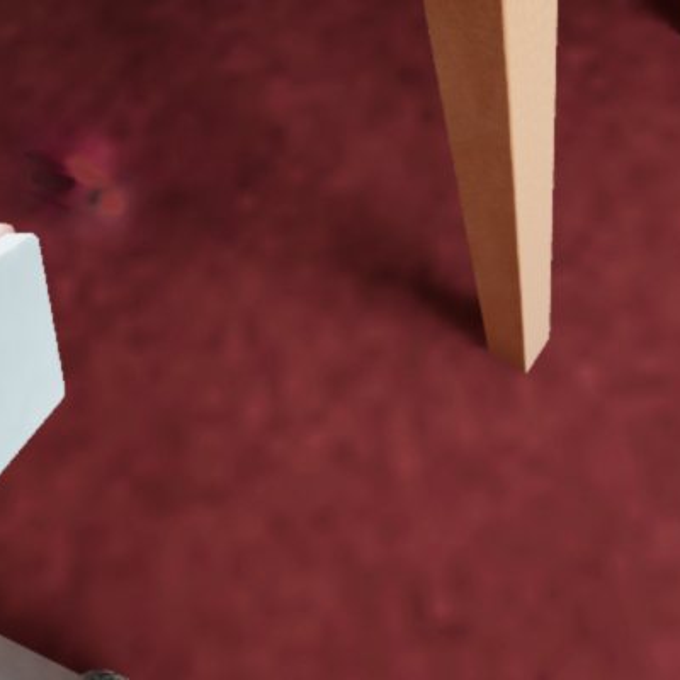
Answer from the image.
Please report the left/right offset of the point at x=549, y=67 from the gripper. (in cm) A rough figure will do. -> Right: 7 centimetres.
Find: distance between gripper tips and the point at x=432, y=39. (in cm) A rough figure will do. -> Around 35 centimetres.
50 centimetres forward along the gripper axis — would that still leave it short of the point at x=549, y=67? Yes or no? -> No.
